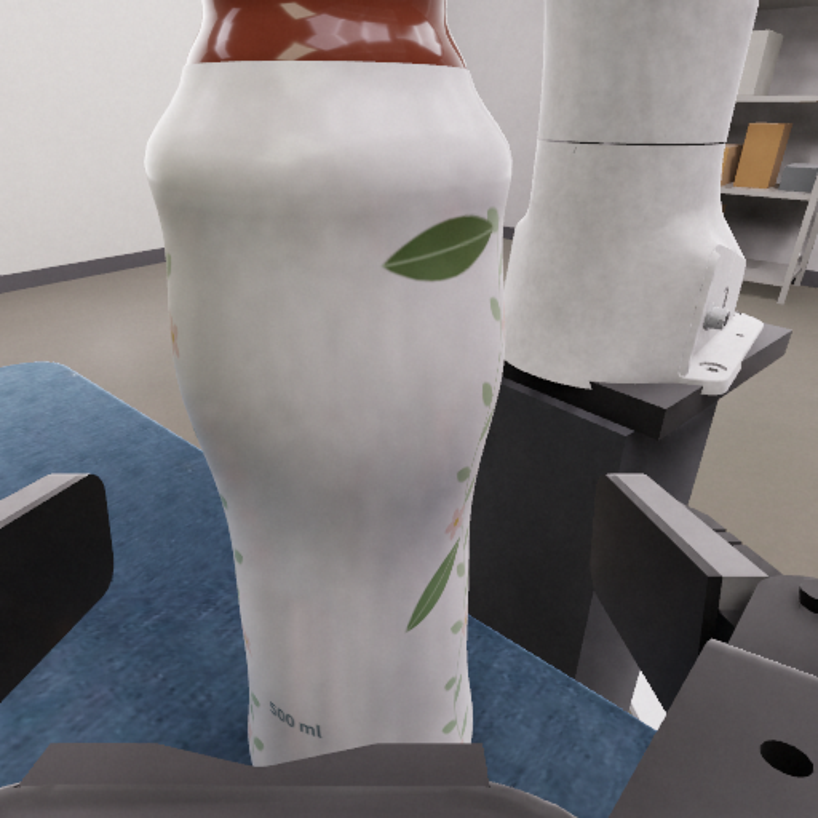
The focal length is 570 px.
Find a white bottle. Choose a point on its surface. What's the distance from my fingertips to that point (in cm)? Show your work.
Where the fingertips would meet: pixel (354, 512), depth ≈ 10.7 cm
White bottle: pixel (288, 251), depth ≈ 7.5 cm
Ahead = object depth - fingertip depth = 7.5 - 10.7 = -3.2 cm
Right of the fingertips ≈ -0.6 cm
Down from the fingertips ≈ -4.0 cm
Distance = √(ahead² + right² + down²) = √((-3.2)² + (-0.6)² + (-4.0)²) = 5.2 cm
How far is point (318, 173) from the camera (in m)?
0.070
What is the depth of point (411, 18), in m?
0.076
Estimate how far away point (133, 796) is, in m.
0.036
